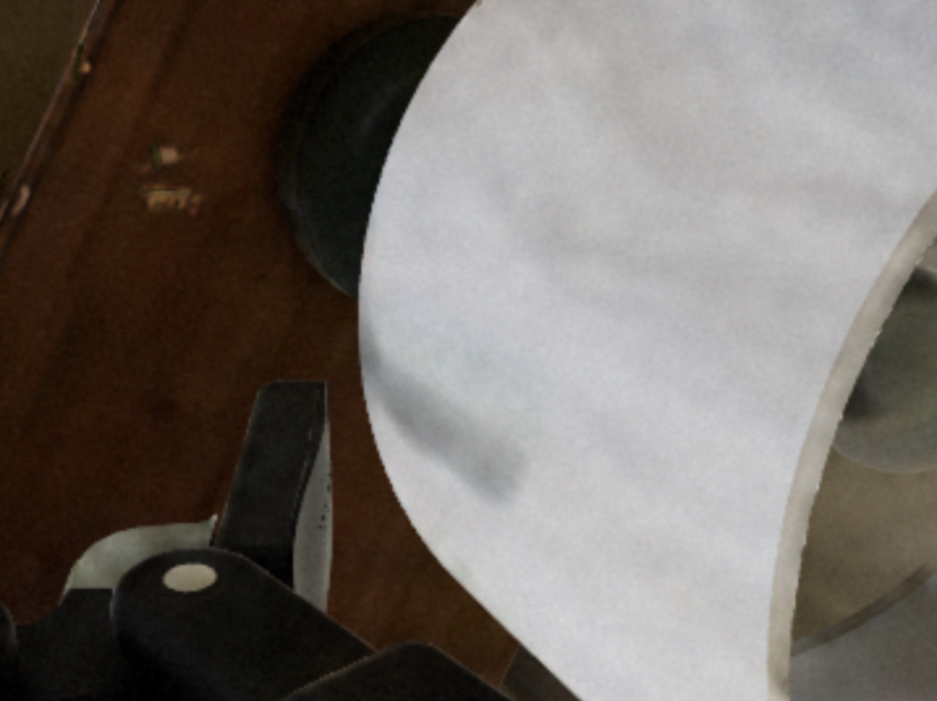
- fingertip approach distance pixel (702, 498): 10 cm
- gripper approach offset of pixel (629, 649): 12 cm
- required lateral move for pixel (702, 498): right
